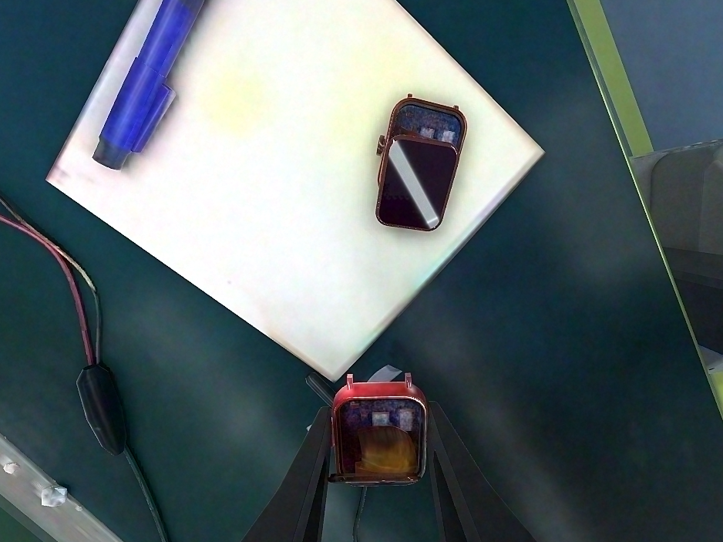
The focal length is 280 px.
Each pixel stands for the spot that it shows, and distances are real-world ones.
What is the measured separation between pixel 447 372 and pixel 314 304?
3.62 inches

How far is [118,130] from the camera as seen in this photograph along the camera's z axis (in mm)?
132

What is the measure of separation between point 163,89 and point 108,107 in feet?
0.110

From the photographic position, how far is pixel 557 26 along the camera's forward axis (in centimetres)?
12.6

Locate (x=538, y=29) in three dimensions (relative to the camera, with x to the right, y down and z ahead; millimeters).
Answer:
(82, -112, 127)

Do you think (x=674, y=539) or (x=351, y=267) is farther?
(x=674, y=539)

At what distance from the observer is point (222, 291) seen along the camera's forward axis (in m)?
0.160

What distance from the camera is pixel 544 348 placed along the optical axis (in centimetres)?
16.3

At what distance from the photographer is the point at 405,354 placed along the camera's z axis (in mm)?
167

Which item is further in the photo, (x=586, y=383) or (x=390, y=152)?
(x=586, y=383)

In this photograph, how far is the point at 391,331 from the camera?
0.538 ft

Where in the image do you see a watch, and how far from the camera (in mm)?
[381, 427], 103 mm

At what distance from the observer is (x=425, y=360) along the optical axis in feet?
0.549

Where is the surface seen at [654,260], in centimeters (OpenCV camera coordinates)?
(16.3, -0.6, 14.8)

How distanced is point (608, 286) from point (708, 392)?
103 mm

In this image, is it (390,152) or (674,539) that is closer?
(390,152)

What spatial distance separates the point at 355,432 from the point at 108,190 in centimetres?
17.2

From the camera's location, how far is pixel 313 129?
139 millimetres

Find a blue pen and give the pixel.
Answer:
(163, 40)
